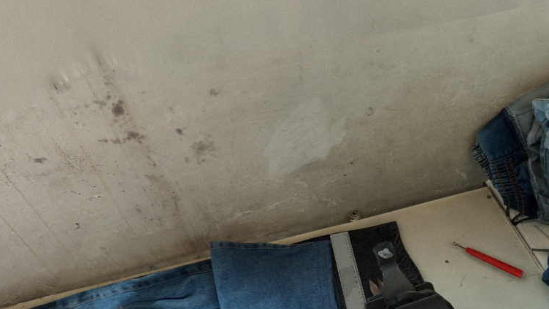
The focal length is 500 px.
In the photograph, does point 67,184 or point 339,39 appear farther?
point 67,184

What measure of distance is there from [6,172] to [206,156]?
288 mm

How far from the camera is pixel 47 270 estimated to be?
35.18 inches

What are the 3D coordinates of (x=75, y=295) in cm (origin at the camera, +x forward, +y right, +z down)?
(89.0, -35.8, 25.4)

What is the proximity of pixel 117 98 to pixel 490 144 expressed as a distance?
1.942 ft

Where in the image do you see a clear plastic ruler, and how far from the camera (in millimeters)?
(352, 277), 847 millimeters

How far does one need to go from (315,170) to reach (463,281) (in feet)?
1.006

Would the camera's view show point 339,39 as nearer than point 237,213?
Yes

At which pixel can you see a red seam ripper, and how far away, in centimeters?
(491, 259), 82.6 centimeters

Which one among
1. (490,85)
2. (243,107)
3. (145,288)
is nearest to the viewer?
(243,107)

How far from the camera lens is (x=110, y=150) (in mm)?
733

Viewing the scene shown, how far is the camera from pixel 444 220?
90.7 centimetres

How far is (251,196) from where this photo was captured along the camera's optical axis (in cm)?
86.3

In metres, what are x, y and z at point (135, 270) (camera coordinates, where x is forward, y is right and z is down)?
(0.943, -0.265, 0.221)

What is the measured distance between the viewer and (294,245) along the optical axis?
0.895m

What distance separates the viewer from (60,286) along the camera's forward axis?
932 millimetres

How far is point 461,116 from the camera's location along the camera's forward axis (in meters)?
0.831

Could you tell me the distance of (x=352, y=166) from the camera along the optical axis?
86.2cm

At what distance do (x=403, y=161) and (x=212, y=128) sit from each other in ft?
1.158
